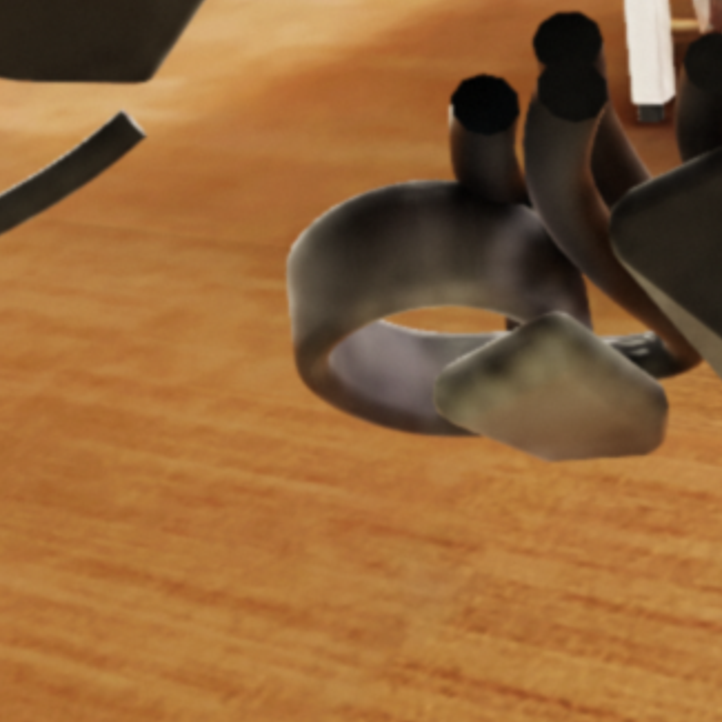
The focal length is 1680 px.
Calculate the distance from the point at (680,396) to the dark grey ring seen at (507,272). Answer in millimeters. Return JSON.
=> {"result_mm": 1453}
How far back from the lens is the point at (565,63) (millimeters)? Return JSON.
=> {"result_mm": 179}
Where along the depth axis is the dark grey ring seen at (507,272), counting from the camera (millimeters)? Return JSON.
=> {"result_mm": 200}
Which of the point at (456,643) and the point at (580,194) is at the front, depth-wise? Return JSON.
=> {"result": "point at (580,194)"}
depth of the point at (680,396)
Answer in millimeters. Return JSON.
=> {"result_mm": 1622}
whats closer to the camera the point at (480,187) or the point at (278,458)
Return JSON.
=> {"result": "point at (480,187)"}
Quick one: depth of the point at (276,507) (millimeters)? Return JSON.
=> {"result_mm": 1526}
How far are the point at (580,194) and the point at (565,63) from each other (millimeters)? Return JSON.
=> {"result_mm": 21}
